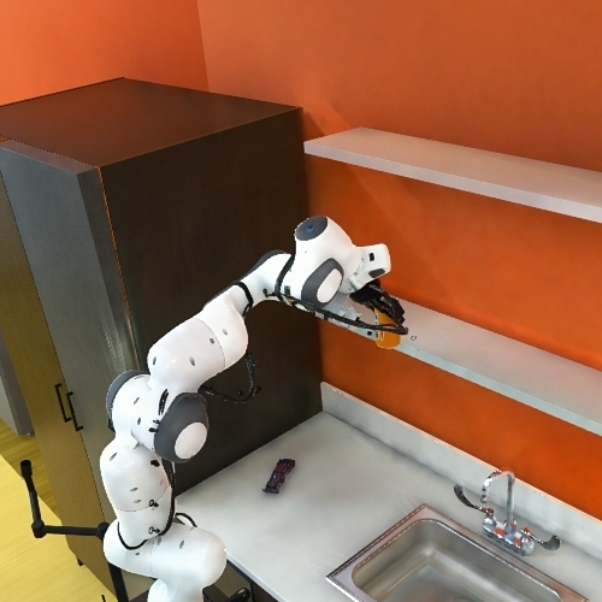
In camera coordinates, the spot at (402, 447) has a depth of 2.31 meters.
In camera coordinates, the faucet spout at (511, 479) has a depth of 1.89 meters.
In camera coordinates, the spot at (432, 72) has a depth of 1.78 meters.
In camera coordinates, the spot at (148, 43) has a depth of 2.57 meters.
